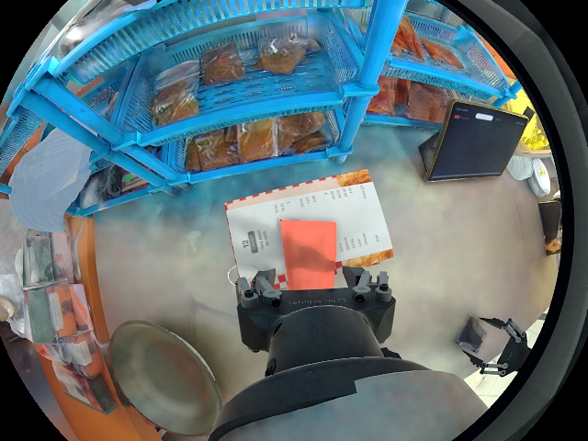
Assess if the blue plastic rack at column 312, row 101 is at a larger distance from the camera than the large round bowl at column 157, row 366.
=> No
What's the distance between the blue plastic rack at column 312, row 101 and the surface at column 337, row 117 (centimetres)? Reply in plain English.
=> Straight-line distance, the blue plastic rack at column 312, row 101 to the surface at column 337, row 117: 15.1 cm.
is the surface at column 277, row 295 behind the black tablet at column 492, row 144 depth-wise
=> No
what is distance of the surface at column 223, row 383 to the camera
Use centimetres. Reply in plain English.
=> Seen from the camera, the surface at column 223, row 383 lies at a depth of 30.3 cm.
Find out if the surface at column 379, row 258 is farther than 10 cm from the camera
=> Yes
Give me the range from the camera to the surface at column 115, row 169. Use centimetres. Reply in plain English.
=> Looking through the camera, the surface at column 115, row 169 is about 32.3 cm away.
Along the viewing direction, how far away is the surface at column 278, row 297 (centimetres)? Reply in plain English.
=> The surface at column 278, row 297 is at a depth of 11.6 cm.
